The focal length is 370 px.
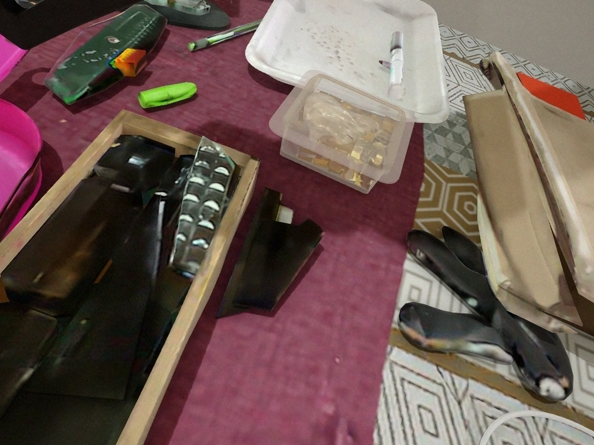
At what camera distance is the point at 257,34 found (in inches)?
14.94

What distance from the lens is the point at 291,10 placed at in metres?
0.45

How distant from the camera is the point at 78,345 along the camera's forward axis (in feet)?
0.51

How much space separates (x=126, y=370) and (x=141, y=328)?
1.9 centimetres

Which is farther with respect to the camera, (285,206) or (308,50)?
(308,50)

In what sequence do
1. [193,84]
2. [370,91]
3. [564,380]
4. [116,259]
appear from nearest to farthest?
[116,259] < [564,380] < [193,84] < [370,91]

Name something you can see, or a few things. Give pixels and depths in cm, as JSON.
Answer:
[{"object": "black glove", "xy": [550, 355], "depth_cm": 23.3}, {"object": "green utility cutter", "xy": [92, 53], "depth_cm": 29.7}, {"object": "dark angular slab", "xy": [105, 321], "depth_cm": 16.4}]

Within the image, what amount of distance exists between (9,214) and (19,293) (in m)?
0.07

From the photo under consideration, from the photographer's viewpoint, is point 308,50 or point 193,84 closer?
point 193,84

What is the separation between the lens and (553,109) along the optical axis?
13.81 inches

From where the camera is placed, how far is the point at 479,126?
0.34 meters

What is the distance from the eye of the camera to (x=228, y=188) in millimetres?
223

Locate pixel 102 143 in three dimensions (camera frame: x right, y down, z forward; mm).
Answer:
(-115, -47, 222)

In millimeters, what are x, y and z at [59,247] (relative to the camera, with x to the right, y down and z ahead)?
(-116, 12, 183)

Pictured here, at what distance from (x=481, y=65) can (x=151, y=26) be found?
339 millimetres

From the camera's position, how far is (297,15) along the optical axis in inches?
18.17

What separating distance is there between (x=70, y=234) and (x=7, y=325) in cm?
4.9

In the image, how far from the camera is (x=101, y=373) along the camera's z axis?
15.2 cm
